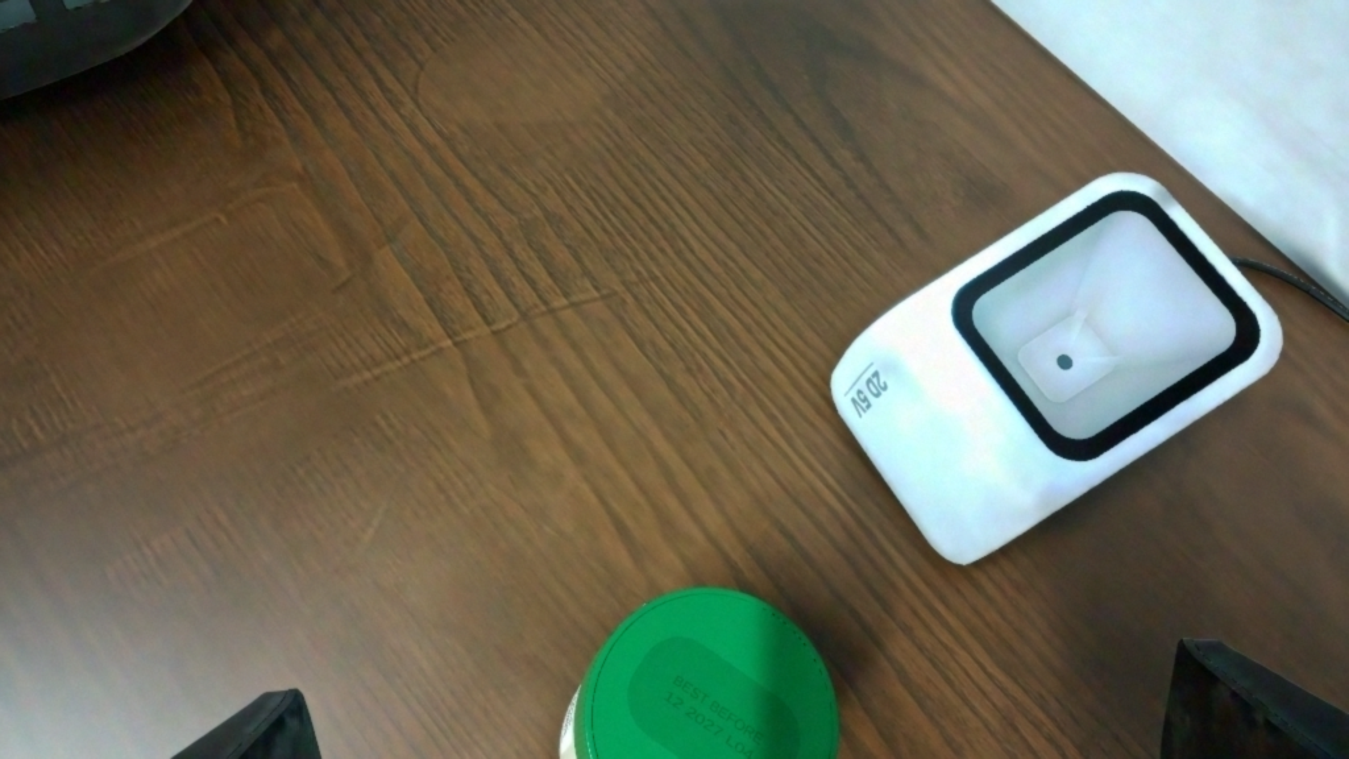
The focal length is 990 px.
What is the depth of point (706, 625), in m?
0.26
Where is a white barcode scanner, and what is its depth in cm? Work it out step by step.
Location: (1133, 355)
Edge pixels: (879, 471), (1219, 250)
Size in pixels = √((1219 - 879)² + (471 - 250)²) = 406 px
True size ≈ 14.0 cm
Depth = focal length × true size / size in pixels = 990 × 14.0 / 406 = 34.1 cm
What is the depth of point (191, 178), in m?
0.39
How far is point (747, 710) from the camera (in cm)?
25.5
